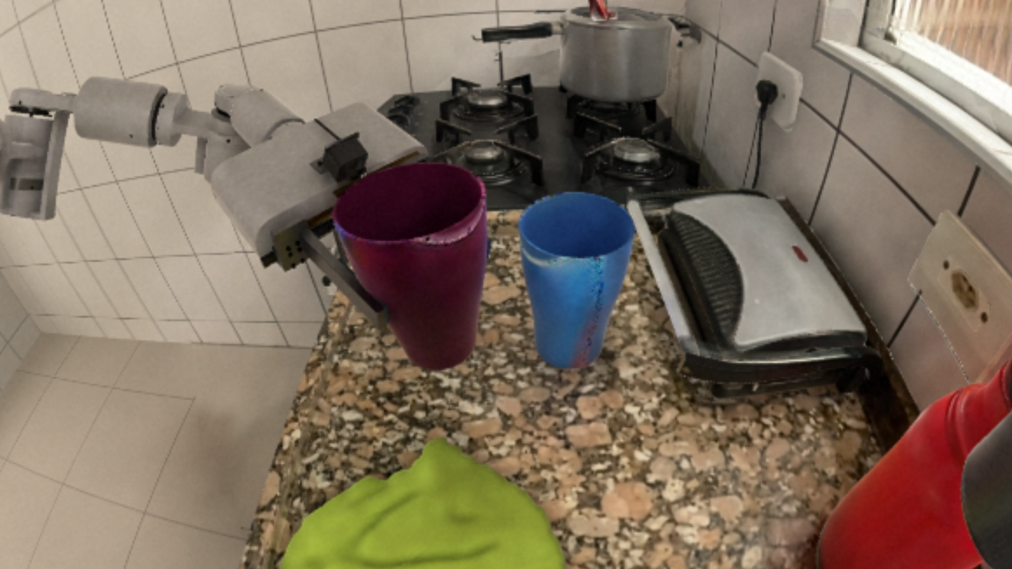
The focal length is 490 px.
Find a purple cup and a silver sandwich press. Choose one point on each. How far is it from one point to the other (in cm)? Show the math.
Purple cup: at (416, 198), depth ≈ 33.6 cm
Silver sandwich press: at (798, 325), depth ≈ 34.5 cm
Difference across the image ≈ 31.6 cm
Depth difference = 34.5 − 33.6 = 0.9 cm
Straight-line distance = √(difference across the image² + depth difference²) = √(31.6² + 0.9²) = 31.6 cm
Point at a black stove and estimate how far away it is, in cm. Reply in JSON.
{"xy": [587, 177], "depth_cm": 65.5}
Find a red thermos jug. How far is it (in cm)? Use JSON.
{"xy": [861, 568], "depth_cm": 21.0}
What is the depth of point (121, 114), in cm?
38.1
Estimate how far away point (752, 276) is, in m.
0.396
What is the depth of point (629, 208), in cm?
50.3
